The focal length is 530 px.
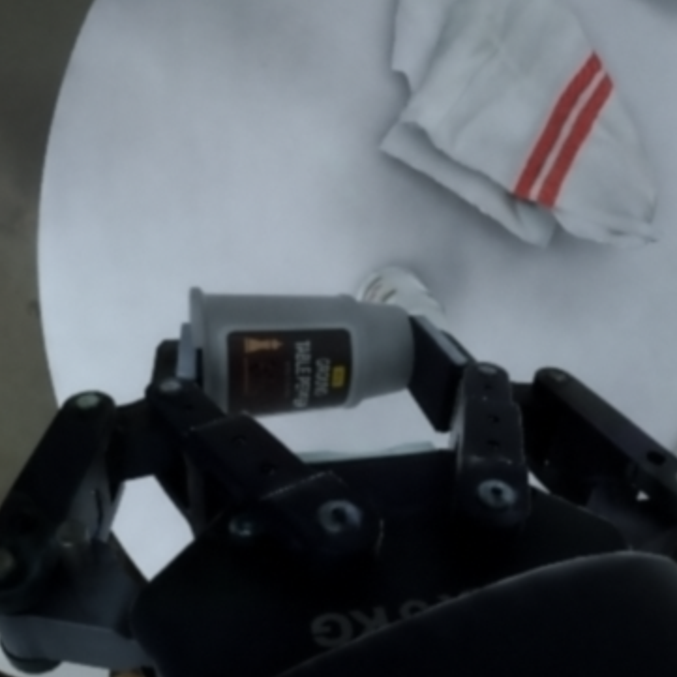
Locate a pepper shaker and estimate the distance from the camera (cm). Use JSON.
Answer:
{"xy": [257, 366], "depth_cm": 14.3}

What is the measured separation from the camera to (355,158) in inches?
11.53

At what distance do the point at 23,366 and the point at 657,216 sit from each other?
1.170m

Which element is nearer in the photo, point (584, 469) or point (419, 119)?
point (584, 469)

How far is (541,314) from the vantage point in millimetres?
339

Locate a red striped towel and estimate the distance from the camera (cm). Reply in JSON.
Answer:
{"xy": [482, 135], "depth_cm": 27.2}

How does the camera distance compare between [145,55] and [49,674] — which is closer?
[145,55]

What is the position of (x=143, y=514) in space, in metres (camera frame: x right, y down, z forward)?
(-0.133, 0.129, 0.343)

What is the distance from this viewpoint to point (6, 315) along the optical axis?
98.2 centimetres

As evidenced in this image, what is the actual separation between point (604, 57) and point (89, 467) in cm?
37.7

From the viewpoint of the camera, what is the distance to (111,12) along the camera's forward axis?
0.245m

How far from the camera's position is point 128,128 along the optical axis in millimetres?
268

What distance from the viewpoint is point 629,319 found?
35.2cm

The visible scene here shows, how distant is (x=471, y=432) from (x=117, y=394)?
27.1cm

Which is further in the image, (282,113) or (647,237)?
(282,113)

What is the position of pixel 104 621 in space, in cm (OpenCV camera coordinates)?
(-3.1, 4.2, 6.4)

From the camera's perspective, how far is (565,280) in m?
0.335

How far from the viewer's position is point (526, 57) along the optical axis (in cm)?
26.2

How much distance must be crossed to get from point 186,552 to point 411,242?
26.4cm
